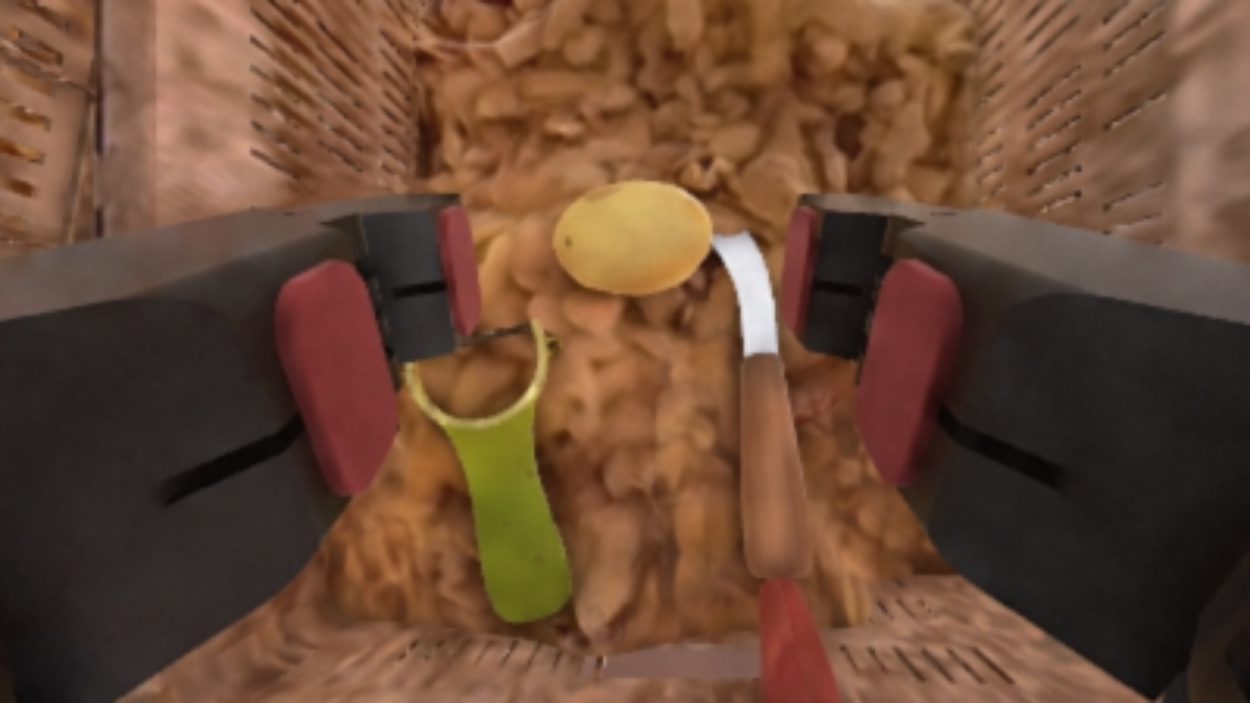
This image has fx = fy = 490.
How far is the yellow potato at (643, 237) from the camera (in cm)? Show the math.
Real span ≈ 6.7 cm
Endpoints: (553, 237), (711, 237)
Span in the image = 711 - 553 = 158 px
Distance = focal length × real span / span in the image = 490 × 6.7 / 158 = 20.8 cm
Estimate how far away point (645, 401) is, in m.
0.222
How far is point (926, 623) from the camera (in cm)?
21.2
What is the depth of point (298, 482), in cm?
6.5
